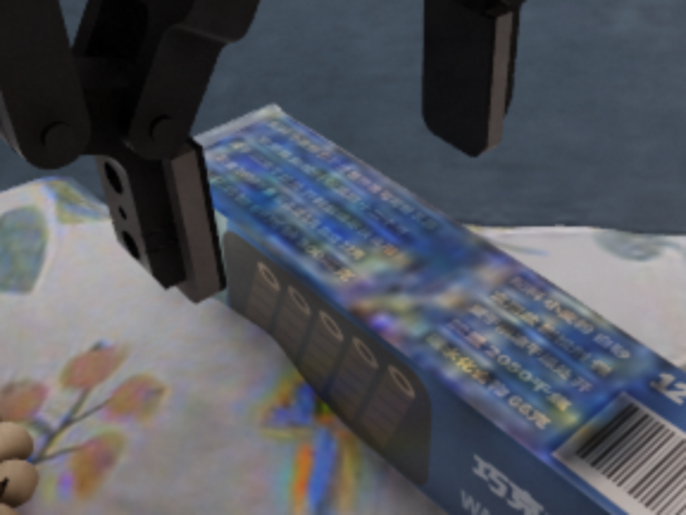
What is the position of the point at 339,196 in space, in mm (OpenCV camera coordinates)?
(-1, -18, 283)

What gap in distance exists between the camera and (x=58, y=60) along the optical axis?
0.484 ft

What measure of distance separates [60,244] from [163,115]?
0.186 metres

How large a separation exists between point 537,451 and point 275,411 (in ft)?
0.310

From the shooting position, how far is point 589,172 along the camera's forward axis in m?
0.377

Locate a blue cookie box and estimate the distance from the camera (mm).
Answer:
(630, 454), 207 mm

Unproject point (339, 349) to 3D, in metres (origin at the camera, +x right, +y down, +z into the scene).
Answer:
(-0.001, 0.025, 0.260)

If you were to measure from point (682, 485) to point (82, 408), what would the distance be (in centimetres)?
17.4

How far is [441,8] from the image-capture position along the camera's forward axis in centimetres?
22.0

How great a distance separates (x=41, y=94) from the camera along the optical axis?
0.488 ft

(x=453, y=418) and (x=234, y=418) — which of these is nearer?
(x=453, y=418)

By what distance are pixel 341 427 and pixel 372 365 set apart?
0.037m

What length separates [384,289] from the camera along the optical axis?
252 mm

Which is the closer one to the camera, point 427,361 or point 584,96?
point 427,361

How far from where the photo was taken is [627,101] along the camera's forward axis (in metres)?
0.417

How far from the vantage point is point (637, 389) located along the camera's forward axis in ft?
0.724

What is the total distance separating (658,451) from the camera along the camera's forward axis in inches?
8.15

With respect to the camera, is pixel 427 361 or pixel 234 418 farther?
pixel 234 418
